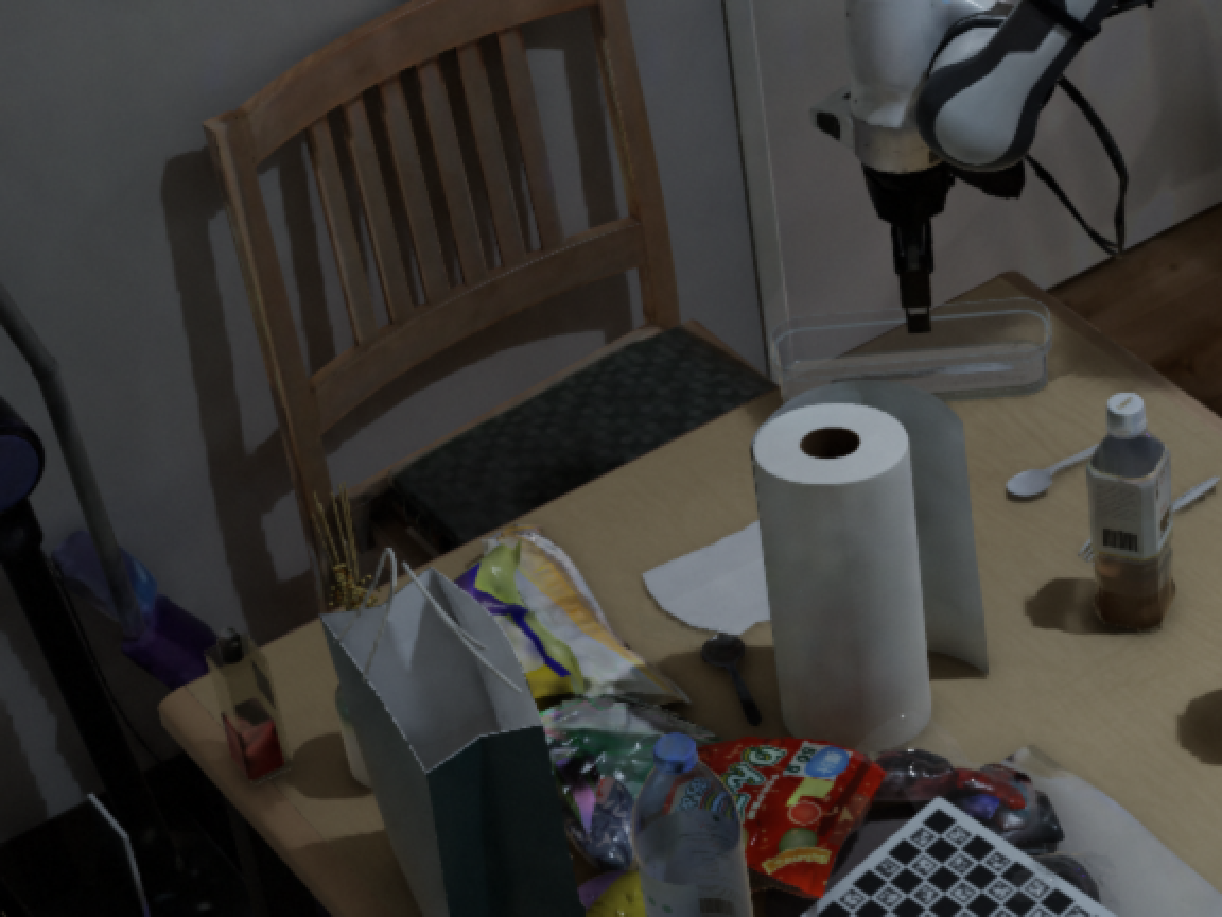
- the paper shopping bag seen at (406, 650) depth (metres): 3.0
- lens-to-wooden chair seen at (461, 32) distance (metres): 3.9
